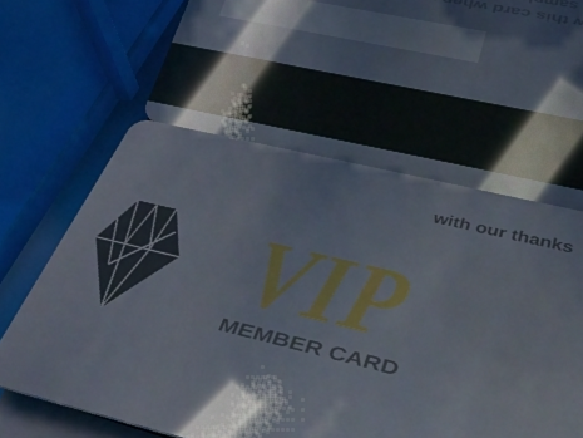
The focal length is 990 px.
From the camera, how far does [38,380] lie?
146mm

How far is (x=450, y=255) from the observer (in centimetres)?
15.3

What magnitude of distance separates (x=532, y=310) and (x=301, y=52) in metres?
0.06

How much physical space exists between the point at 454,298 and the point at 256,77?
0.06 m

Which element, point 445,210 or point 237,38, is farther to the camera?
point 237,38

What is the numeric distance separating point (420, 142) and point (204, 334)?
0.161ft

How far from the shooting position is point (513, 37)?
0.562 feet

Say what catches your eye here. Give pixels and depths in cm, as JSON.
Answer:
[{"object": "white grey card", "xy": [325, 9], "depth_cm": 18.0}]

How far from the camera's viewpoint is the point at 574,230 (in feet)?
0.51

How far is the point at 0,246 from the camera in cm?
16.8

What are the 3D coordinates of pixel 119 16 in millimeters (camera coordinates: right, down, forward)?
(-33, -39, 190)

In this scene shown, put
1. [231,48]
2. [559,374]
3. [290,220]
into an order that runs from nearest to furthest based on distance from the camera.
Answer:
[559,374]
[290,220]
[231,48]

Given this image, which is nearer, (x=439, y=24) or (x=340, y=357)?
(x=340, y=357)

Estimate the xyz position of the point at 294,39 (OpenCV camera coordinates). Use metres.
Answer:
(0.000, -0.033, 0.179)

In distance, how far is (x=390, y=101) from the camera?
0.17m

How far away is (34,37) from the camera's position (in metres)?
0.17

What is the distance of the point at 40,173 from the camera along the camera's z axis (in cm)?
17.5
